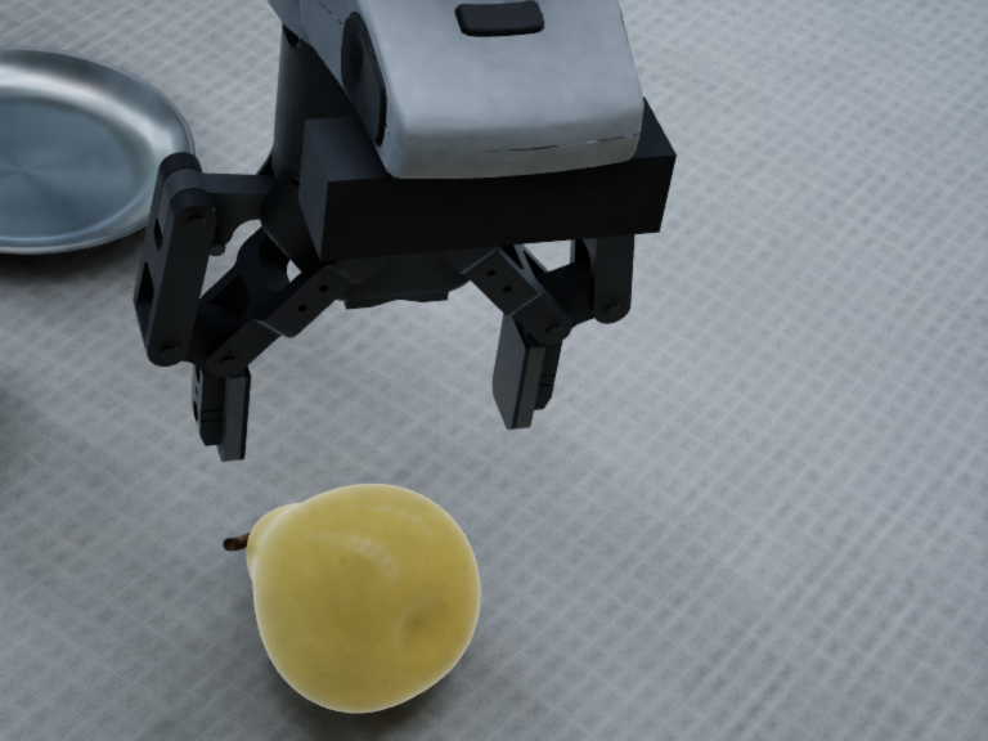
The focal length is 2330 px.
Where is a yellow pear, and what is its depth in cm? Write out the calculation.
Location: (354, 561)
Opposite edges: (261, 637), (473, 550)
Size in pixels = √((473 - 261)² + (637 - 550)²) = 229 px
True size ≈ 7.4 cm
Depth = focal length × true size / size in pixels = 2330 × 7.4 / 229 = 75.3 cm
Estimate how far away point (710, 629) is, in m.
0.830
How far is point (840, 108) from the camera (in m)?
1.093
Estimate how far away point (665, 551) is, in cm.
85.6
